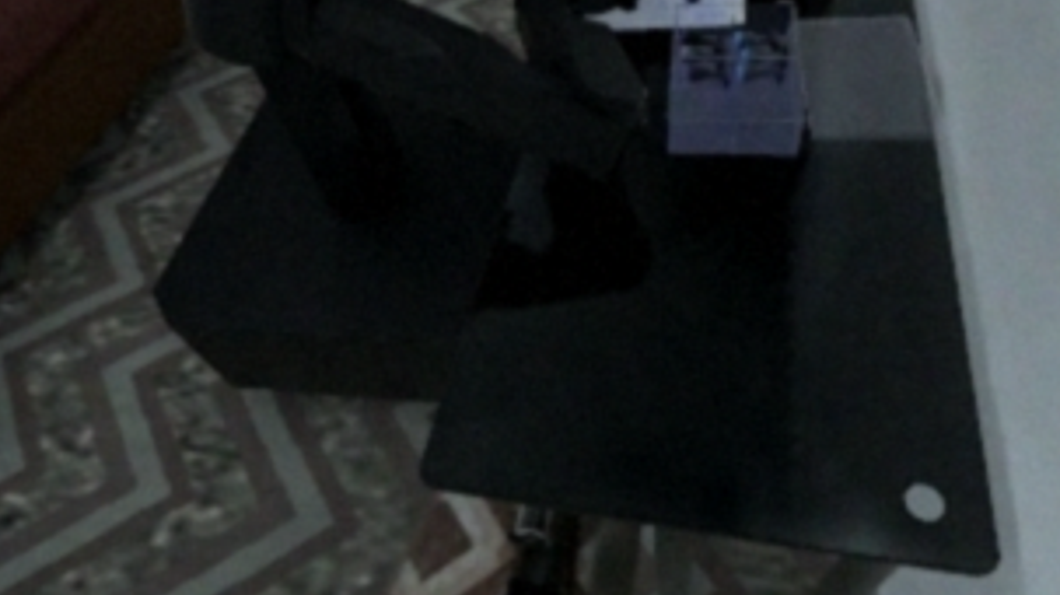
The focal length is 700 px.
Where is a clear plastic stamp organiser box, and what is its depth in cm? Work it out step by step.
Position in the image: (757, 99)
Edge pixels: (672, 77), (800, 77)
Apparent span = 800 − 672 = 128 px
Real span ≈ 16.1 cm
Depth = focal length × real span ÷ apparent span = 700 × 16.1 ÷ 128 = 88.0 cm
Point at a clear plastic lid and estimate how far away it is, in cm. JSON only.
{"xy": [851, 78], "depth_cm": 89.9}
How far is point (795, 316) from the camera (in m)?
0.708
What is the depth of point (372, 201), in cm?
114.4
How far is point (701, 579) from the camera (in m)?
1.012
